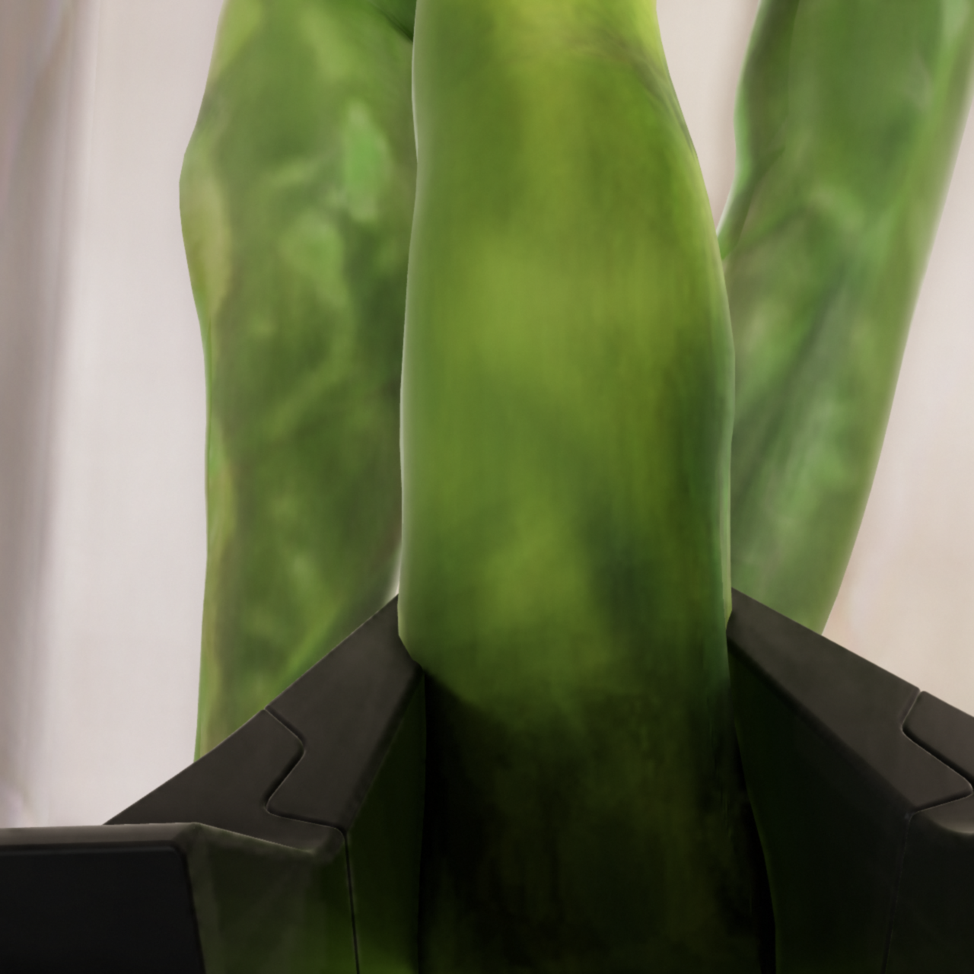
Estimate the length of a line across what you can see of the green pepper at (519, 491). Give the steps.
Physical size ≈ 2.8 cm
Endpoints: (401, 498), (730, 479)
Size in the image = √((730 − 401)² + (498 − 479)²) = 330 px
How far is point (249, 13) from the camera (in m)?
0.163
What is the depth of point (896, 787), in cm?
6.4
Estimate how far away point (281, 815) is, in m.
0.063
